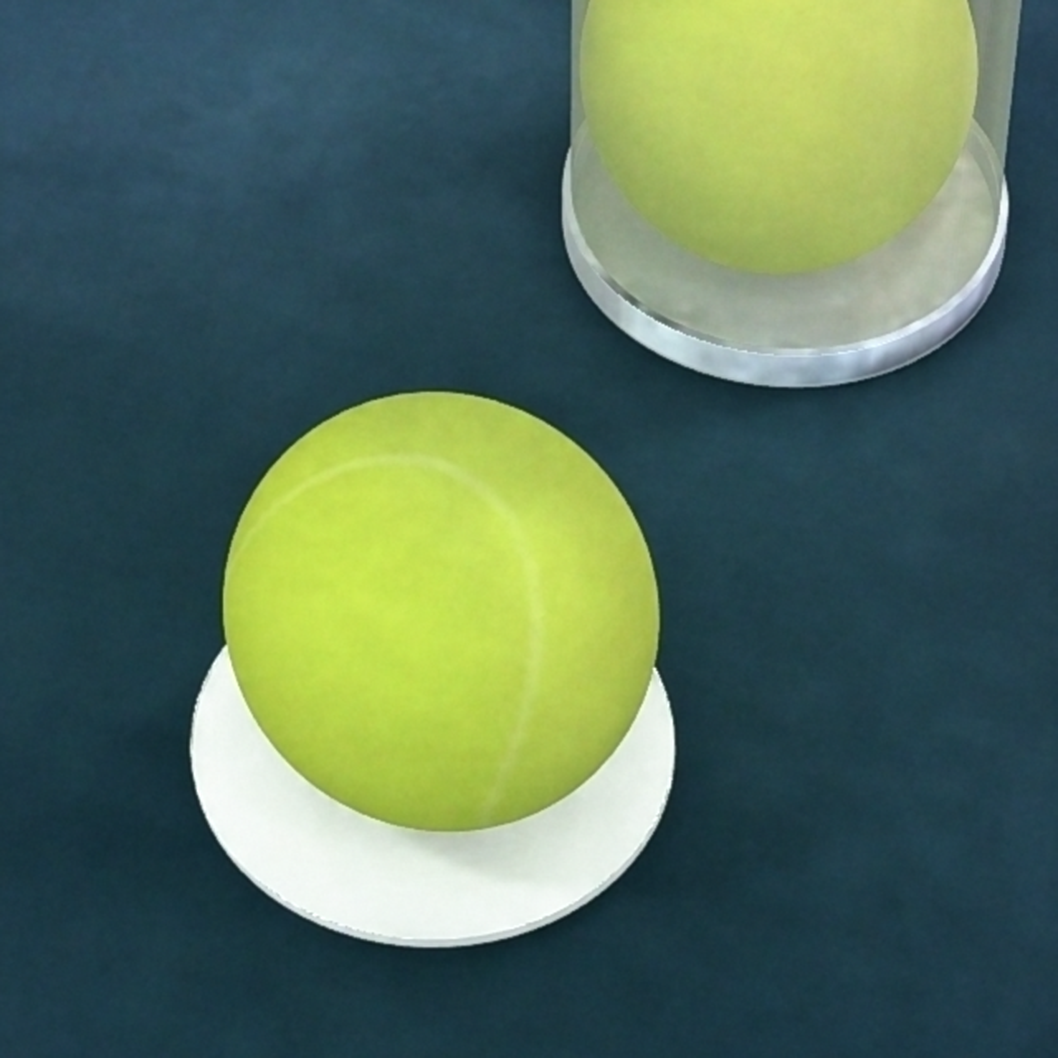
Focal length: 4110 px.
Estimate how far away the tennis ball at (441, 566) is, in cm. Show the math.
Actual size ≈ 6.2 cm
Endpoints: (441, 392), (441, 831)
Size in the image = 831 − 392 = 439 px
Distance = focal length × actual size ÷ size in the image = 4110 × 6.2 ÷ 439 = 58.0 cm
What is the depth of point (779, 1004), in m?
0.590
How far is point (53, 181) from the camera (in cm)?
69.2
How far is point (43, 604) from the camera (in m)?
0.634
